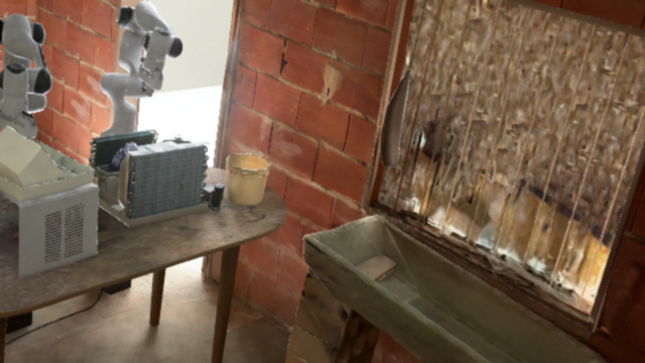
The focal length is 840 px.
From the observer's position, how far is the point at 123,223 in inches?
137.27

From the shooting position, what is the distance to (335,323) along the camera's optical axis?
353.3cm

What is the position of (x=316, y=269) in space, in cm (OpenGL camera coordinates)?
(-2.3, -36.1, -343.5)

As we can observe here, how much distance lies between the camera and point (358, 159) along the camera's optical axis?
3.891 meters

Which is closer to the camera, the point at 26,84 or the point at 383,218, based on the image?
the point at 26,84

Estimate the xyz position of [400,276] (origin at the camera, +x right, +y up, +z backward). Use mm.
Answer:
(344, -419, -3697)

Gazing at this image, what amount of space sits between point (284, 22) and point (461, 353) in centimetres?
183.2

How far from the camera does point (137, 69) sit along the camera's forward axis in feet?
13.478

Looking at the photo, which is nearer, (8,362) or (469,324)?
(469,324)

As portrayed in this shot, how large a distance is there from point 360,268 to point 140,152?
104.3cm

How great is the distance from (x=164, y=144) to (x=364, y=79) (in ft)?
3.062

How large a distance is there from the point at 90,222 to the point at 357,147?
1.309 meters

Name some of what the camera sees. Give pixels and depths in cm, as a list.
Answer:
- white air conditioner casing (37,207): 290.9 cm
- wash sink (423,311): 351.9 cm

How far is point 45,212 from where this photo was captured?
2.943 m

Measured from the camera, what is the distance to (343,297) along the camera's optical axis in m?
3.405

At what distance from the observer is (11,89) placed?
305.6 cm

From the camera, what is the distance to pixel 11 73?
3.041 m
